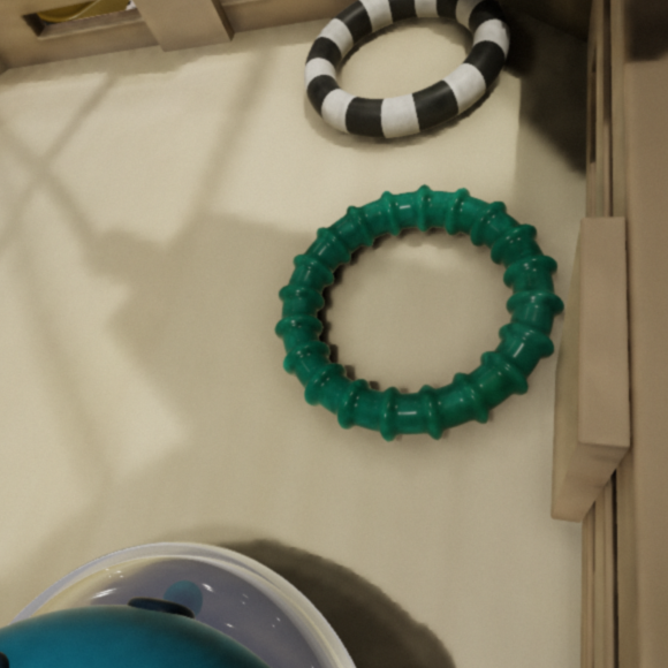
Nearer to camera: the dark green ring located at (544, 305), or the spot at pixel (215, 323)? the dark green ring located at (544, 305)
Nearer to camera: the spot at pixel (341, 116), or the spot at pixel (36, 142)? the spot at pixel (341, 116)
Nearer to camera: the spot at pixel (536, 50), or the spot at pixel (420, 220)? the spot at pixel (420, 220)
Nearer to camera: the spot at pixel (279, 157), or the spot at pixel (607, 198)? the spot at pixel (607, 198)
